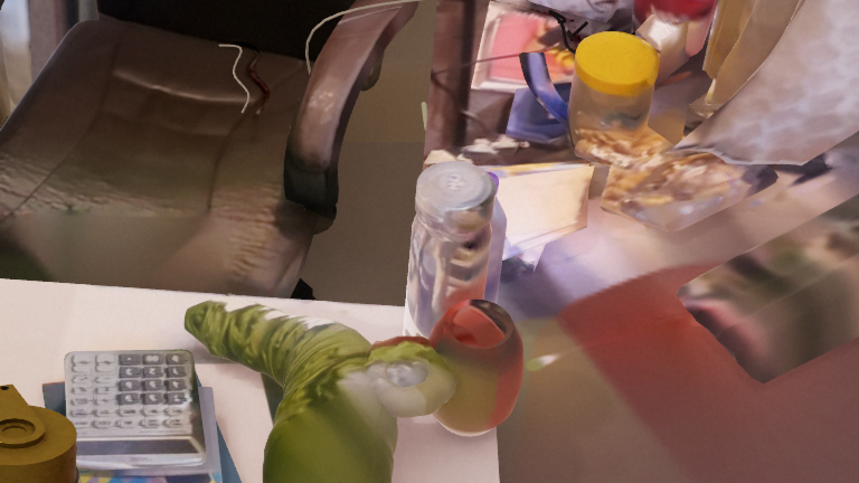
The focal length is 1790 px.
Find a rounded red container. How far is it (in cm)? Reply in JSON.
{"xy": [462, 341], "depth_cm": 193.0}
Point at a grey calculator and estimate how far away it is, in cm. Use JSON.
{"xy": [142, 424], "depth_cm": 182.2}
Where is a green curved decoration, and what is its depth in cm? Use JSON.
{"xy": [354, 435], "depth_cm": 176.2}
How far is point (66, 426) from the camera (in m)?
1.089
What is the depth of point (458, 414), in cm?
188.1
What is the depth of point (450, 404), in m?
1.873
